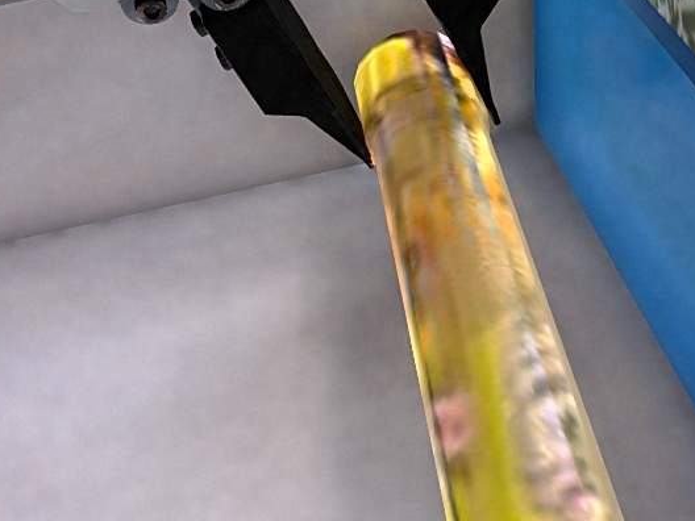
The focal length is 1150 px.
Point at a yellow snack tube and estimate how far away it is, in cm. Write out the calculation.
Pixel: (441, 178)
Edge pixels: (405, 311), (535, 267)
Span in pixels = sqrt((535 - 405)**2 + (311 - 267)**2) = 137 px
Physical span ~ 2.3 cm
Depth = focal length * physical span / span in pixels = 1150 * 2.3 / 137 = 19.3 cm
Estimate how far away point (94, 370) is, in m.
0.242
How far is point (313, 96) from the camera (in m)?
0.221
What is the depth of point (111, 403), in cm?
23.4
